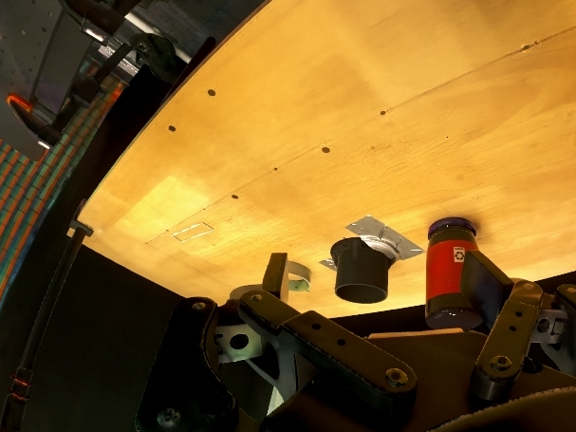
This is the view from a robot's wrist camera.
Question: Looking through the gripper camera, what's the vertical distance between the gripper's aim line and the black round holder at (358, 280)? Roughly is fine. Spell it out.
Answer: six inches down

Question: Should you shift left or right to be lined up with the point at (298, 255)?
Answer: left

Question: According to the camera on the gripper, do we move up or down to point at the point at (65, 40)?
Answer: up

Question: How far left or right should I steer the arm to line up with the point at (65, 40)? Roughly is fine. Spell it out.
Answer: twelve inches left

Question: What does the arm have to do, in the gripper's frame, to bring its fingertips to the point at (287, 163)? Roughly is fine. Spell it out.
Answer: two inches left, zero inches up and nine inches forward

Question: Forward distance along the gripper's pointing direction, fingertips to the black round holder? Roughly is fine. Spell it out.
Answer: eleven inches

